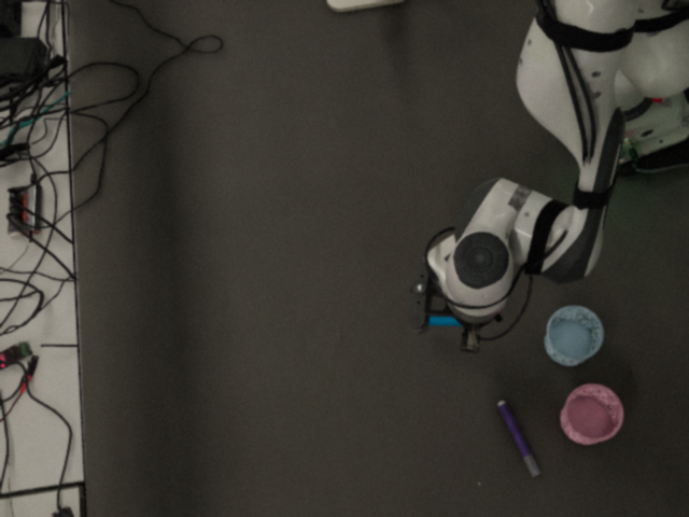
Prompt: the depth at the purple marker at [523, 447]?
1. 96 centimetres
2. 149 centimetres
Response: 2.

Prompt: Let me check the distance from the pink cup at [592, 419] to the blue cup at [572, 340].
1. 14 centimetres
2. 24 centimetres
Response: 1.

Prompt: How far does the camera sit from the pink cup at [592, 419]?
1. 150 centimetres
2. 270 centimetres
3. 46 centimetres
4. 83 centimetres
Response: 1.

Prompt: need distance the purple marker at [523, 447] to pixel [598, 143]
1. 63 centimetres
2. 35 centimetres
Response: 1.

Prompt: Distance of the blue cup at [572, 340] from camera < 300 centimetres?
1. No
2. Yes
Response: 2.

